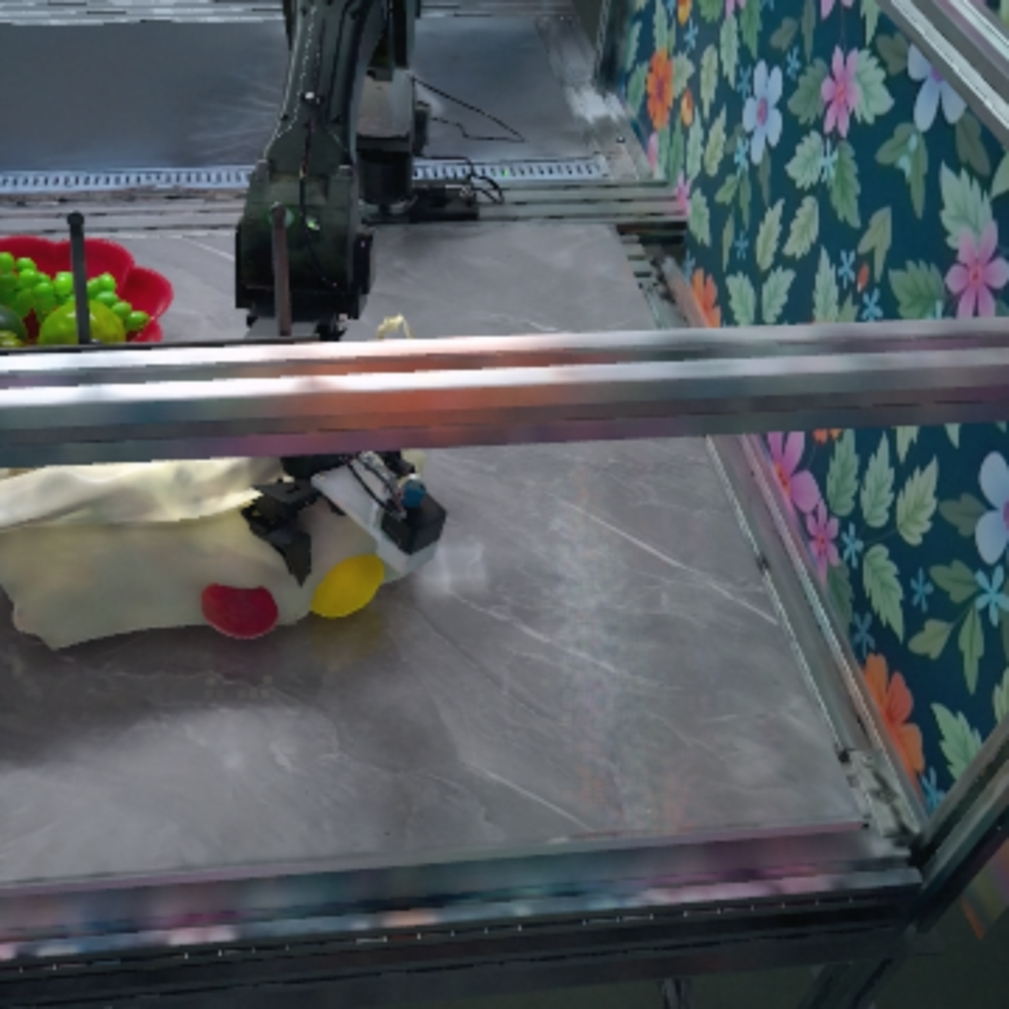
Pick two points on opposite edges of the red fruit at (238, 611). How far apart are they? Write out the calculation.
Actual span ≈ 5.4 cm
Edge pixels: (202, 609), (279, 614)
Span in pixels = √((279 - 202)² + (614 - 609)²) = 77 px
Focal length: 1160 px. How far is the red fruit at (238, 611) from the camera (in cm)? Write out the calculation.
Depth = focal length · actual span / span in pixels = 1160 · 5.4 / 77 = 81.4 cm
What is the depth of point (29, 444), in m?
0.415
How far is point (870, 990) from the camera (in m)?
0.872
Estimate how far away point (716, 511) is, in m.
0.941
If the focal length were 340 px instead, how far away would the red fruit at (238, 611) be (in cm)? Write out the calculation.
Depth = focal length · actual span / span in pixels = 340 · 5.4 / 77 = 23.8 cm
